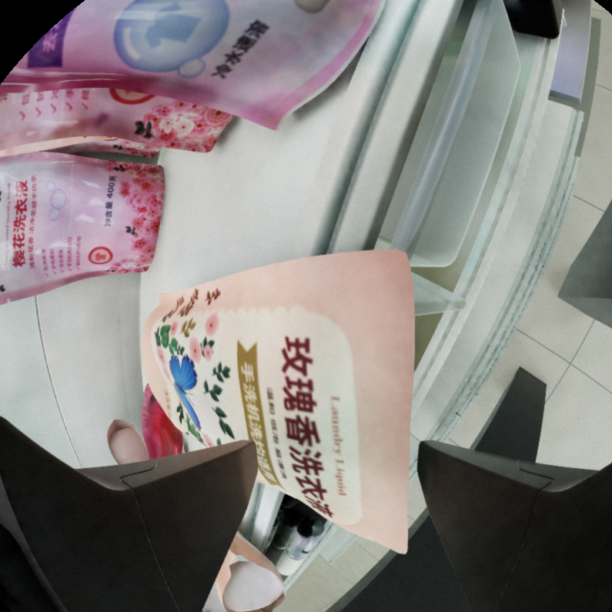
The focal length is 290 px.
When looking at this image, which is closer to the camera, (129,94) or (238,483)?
(238,483)

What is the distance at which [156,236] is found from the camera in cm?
24.8

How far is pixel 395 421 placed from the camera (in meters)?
0.065

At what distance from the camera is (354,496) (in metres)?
0.079

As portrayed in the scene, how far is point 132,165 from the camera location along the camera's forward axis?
21.9 centimetres

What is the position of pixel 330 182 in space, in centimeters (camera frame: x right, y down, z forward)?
(0.7, -4.1, 9.1)

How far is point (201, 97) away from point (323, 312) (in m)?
0.084

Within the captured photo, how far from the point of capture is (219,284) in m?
0.114

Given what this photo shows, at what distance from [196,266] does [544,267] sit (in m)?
1.065

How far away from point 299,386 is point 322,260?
0.119 feet

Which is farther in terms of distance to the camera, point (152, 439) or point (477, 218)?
point (477, 218)

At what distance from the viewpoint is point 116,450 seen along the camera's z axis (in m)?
0.249

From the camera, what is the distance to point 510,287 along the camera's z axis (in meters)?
0.496

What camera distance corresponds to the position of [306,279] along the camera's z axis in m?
0.080

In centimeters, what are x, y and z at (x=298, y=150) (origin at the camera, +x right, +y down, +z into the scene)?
(-0.4, -6.1, 10.5)

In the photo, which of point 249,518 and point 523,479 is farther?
point 249,518

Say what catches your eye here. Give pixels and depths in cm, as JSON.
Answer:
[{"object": "peach pouch", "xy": [338, 386], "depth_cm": 7.6}, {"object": "pink floral pouch", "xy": [89, 227], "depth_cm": 20.6}]
